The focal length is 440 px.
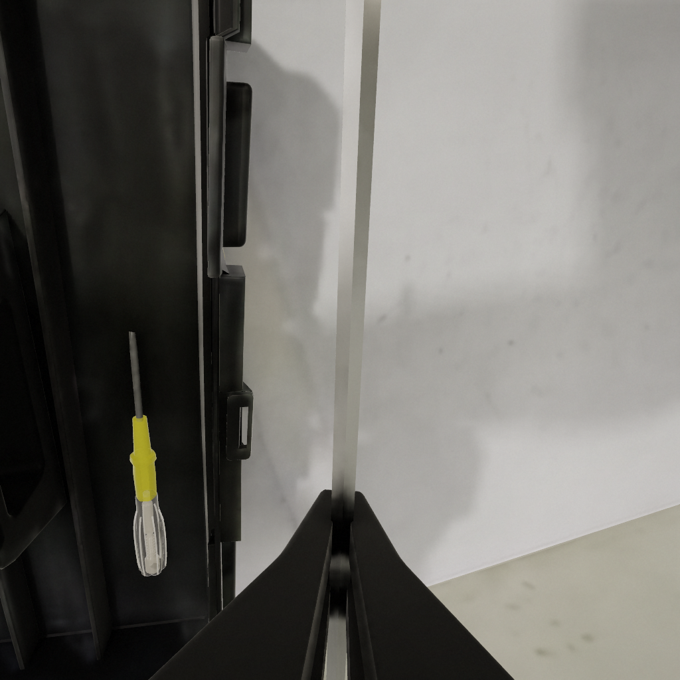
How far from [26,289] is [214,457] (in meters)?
0.110

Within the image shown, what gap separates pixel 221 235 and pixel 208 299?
30 mm

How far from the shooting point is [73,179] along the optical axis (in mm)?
175

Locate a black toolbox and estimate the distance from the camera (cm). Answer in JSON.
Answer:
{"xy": [234, 182], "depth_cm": 15.1}

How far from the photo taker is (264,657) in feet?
0.161

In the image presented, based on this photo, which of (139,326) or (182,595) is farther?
(182,595)

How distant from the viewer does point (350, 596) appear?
0.301 feet

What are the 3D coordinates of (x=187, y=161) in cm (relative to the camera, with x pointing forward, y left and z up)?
(18.0, 6.3, 7.4)

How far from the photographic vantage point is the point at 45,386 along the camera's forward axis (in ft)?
0.677

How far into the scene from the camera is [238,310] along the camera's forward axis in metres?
0.159

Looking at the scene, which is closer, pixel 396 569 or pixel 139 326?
pixel 396 569

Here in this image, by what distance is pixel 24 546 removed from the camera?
0.186 meters

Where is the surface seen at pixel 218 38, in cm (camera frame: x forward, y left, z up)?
(12.2, 3.4, 8.5)

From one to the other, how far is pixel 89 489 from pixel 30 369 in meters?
0.075

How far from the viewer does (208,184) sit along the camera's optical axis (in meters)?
0.138

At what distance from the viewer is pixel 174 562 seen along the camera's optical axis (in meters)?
0.262

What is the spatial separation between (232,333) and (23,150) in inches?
3.91

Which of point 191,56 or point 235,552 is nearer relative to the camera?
point 191,56
